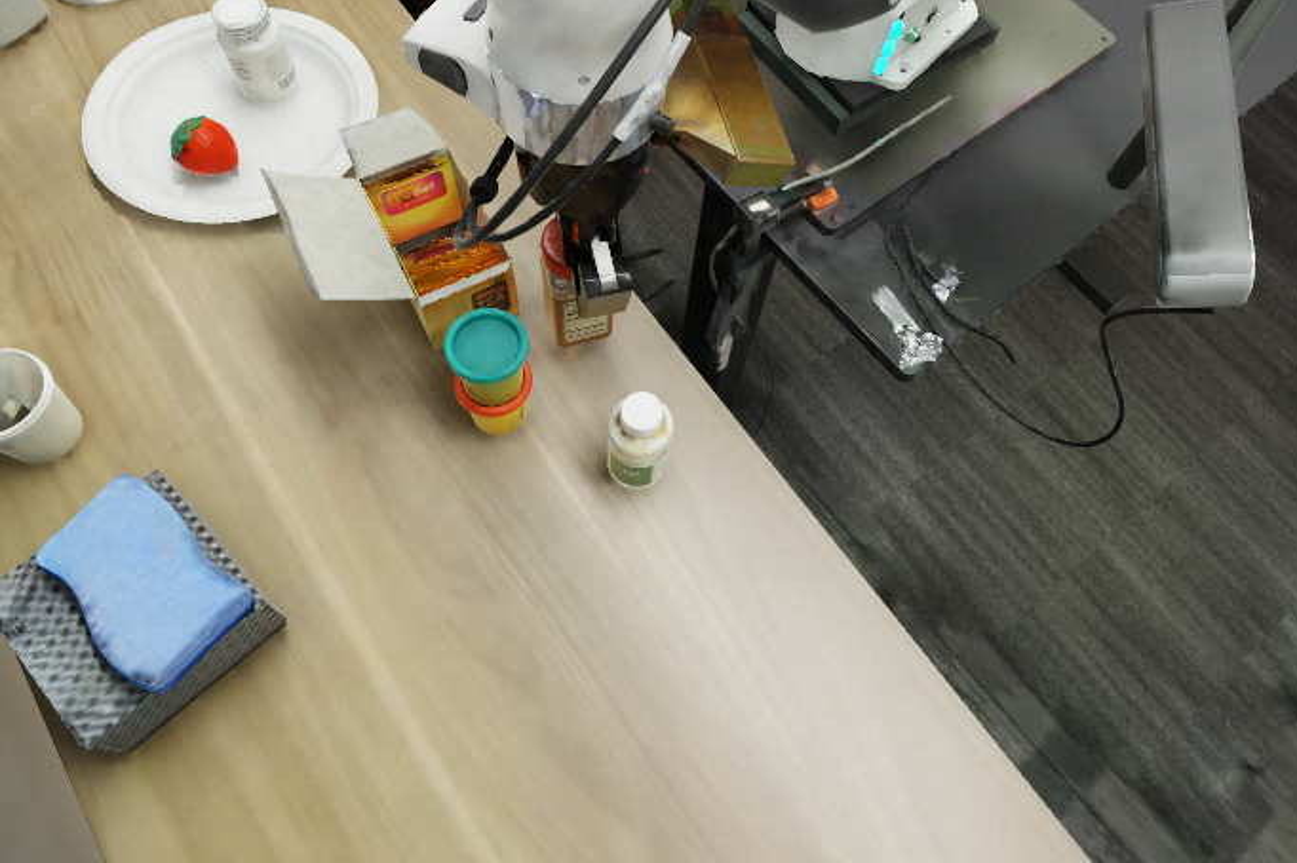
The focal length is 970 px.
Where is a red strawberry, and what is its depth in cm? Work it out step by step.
Location: (198, 151)
Edges: (204, 116), (204, 174)
Span in the image = 174 − 116 = 58 px
Physical span ≈ 4.4 cm
Depth = focal length × physical span ÷ span in the image = 970 × 4.4 ÷ 58 = 73.6 cm
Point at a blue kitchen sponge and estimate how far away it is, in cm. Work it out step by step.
Location: (128, 565)
Edges: (75, 515), (205, 653)
Span in the image = √((205 − 75)² + (653 − 515)²) = 190 px
Physical span ≈ 11.1 cm
Depth = focal length × physical span ÷ span in the image = 970 × 11.1 ÷ 190 = 56.7 cm
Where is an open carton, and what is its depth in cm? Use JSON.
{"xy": [390, 154], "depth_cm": 69.3}
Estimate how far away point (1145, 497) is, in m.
1.89
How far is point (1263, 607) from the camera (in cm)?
180.5
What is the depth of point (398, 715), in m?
0.59
